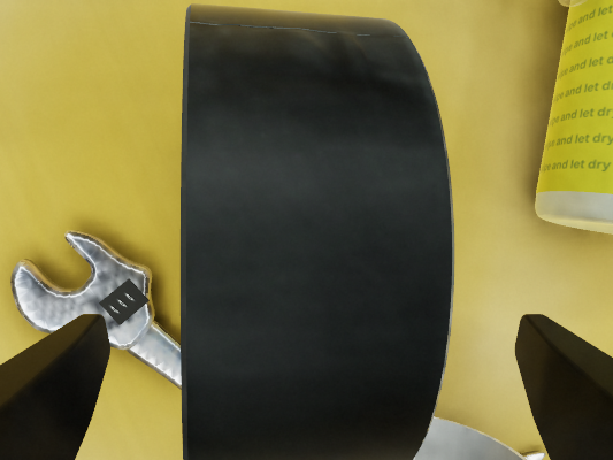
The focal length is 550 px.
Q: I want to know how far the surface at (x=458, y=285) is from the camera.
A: 9.3 inches
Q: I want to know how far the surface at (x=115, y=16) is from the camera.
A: 8.1 inches
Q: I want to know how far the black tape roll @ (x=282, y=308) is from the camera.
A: 3.7 inches
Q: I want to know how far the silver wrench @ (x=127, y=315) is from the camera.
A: 7.9 inches
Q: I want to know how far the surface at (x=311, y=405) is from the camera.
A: 4.0 inches
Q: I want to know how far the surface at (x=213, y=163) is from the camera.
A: 3.7 inches
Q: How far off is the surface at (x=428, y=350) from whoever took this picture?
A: 4.0 inches
